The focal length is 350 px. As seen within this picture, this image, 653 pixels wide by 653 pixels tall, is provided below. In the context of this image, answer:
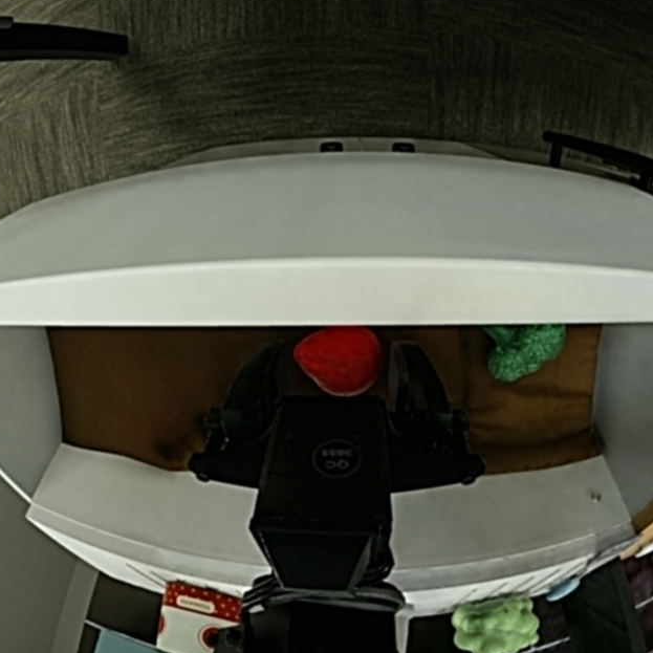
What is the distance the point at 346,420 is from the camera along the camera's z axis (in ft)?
0.274

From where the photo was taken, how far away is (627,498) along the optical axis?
135 mm

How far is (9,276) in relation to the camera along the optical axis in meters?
0.058

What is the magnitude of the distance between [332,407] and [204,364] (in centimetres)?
11.9

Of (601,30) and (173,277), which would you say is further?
(601,30)

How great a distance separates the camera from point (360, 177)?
0.325 ft

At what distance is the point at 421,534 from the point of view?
5.89 inches

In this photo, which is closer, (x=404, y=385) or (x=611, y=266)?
(x=611, y=266)

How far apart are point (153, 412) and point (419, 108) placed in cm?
55.2

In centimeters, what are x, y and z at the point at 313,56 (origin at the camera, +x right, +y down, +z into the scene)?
(-2.8, -42.4, 43.1)

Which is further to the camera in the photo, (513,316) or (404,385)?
(404,385)

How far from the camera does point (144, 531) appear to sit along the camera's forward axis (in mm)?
150

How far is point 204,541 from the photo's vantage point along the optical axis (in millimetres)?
150

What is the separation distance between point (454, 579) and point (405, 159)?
0.637 feet

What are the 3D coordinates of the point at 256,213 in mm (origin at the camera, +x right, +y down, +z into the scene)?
(-15, -24, 71)

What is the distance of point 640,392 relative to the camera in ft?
0.452

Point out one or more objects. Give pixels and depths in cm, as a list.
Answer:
- red fruit [346,367]: 14.4 cm
- light green bumpy food [507,621]: 13.4 cm

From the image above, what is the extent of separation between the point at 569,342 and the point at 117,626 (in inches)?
15.38
